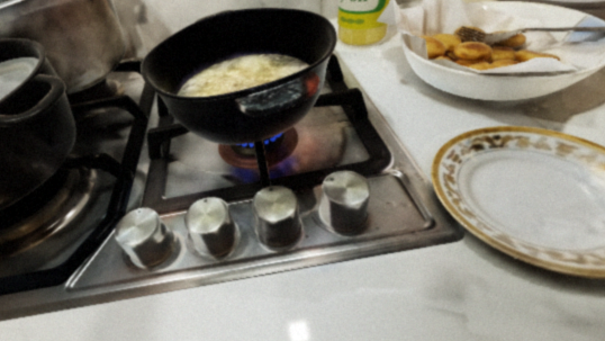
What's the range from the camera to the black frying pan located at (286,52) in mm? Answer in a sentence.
From the lens, the black frying pan located at (286,52) is about 351 mm away.

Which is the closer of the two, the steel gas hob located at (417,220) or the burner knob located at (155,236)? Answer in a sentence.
Of the steel gas hob located at (417,220) and the burner knob located at (155,236), the one in front from the camera's view is the burner knob.

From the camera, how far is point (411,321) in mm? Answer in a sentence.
Seen from the camera, point (411,321) lies at a depth of 208 mm.

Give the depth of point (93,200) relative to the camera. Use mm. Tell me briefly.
Point (93,200) lies at roughly 291 mm from the camera.

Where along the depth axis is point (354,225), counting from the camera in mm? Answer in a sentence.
As far as I can tell, point (354,225) is 252 mm from the camera.

